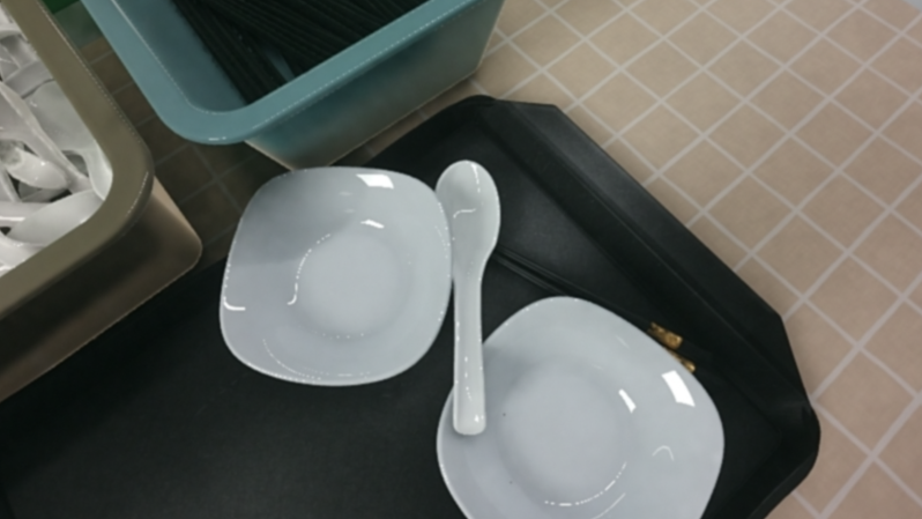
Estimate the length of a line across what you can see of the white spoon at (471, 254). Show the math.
Physical size ≈ 15.5 cm
Opposite edges: (464, 160), (485, 426)
Apparent size = √((485 - 464)² + (426 - 160)²) = 267 px
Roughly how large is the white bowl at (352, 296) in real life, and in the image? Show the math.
Physical size ≈ 12.6 cm
Opposite edges: (227, 262), (450, 289)
Apparent size = √((450 - 227)² + (289 - 262)²) = 225 px
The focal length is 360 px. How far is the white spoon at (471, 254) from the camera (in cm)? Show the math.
Distance = focal length × physical size / apparent size = 360 × 15.5 / 267 = 20.9 cm
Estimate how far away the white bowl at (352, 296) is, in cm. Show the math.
Distance = focal length × physical size / apparent size = 360 × 12.6 / 225 = 20.2 cm
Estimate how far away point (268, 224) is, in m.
0.214
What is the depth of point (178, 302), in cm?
21.3
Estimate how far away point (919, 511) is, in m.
0.193
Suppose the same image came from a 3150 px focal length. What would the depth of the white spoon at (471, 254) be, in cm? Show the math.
Distance = focal length × physical size / apparent size = 3150 × 15.5 / 267 = 182.9 cm
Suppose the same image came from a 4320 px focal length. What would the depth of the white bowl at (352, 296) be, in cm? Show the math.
Distance = focal length × physical size / apparent size = 4320 × 12.6 / 225 = 241.9 cm
